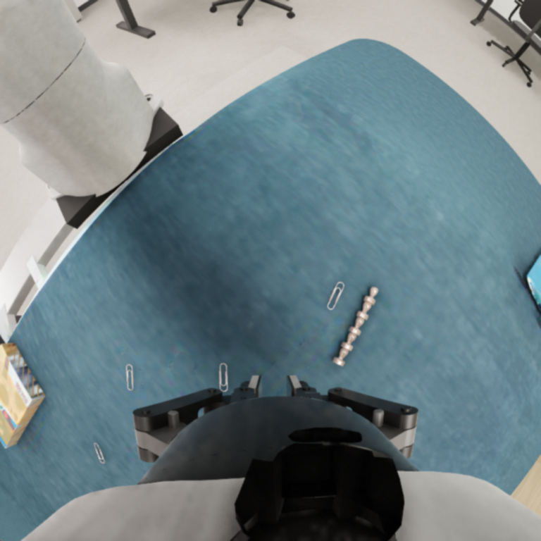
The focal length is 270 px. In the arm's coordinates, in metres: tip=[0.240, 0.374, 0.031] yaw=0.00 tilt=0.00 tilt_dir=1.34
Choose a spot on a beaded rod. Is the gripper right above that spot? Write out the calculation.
Beaded rod: at (353, 333)
Where the gripper would land: (273, 373)
Offset right in the picture ≈ 0.073 m
Offset up in the picture ≈ 0.038 m
Picture right, in the arm's axes = (cos(yaw), sin(yaw)) = (cos(0.00), sin(0.00)) = (1.000, 0.000)
Picture up, in the arm's axes = (-sin(yaw), cos(yaw)) = (0.000, 1.000)
Move = offset right * picture right + offset up * picture up = 0.073 * (1.000, 0.000) + 0.038 * (0.000, 1.000) = (0.073, 0.038) m
New position = tip + move = (0.240, 0.374) + (0.073, 0.038) = (0.313, 0.412) m
Distance to move = sqrt(0.073^2 + 0.038^2) = 0.082 m
Lined up (within 0.02 m)? 0.082 >= 0.02, so no
